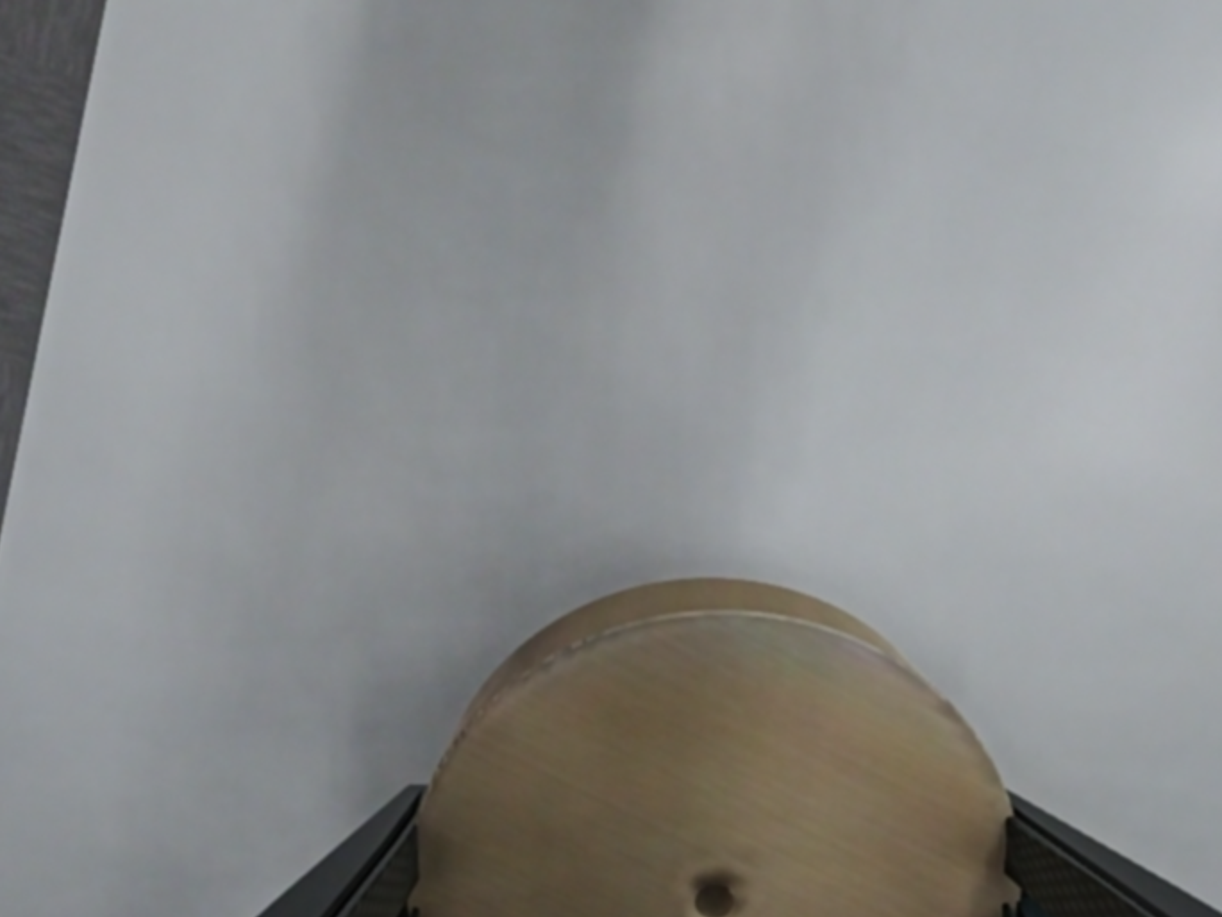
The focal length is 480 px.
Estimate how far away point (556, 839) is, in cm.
6.9
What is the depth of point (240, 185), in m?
0.104
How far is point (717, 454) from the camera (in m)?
0.109
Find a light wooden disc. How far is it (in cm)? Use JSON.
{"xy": [602, 880], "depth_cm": 7.0}
